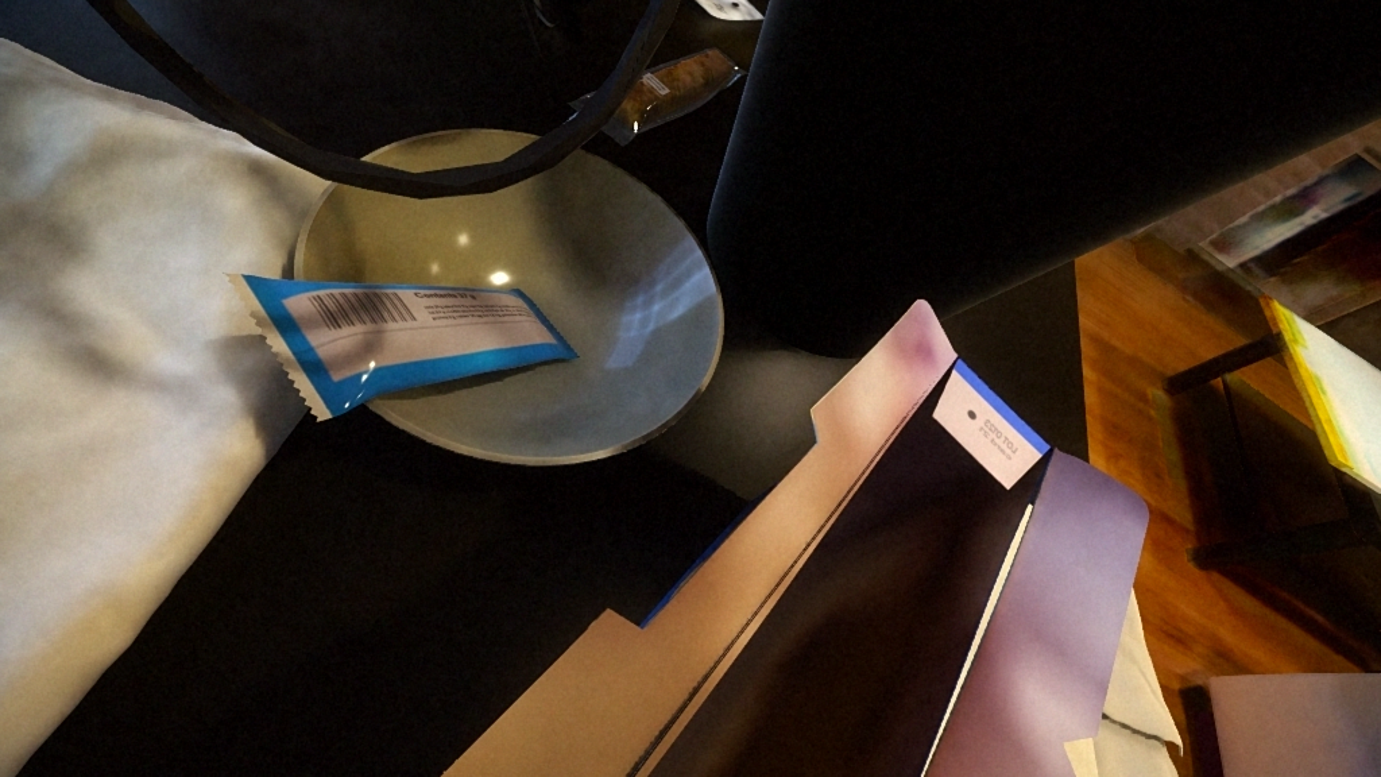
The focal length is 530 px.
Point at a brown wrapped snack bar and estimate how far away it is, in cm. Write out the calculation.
Position in the image: (656, 104)
Opposite edges: (656, 66), (682, 115)
Span in the image = sqrt((682 - 656)^2 + (115 - 66)^2) = 55 px
Physical span ≈ 3.8 cm
Depth = focal length * physical span / span in the image = 530 * 3.8 / 55 = 36.6 cm
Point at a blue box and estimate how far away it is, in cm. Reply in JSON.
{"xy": [746, 688], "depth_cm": 19.1}
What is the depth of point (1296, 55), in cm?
13.8
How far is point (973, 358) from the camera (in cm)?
40.4
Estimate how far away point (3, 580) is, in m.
0.158
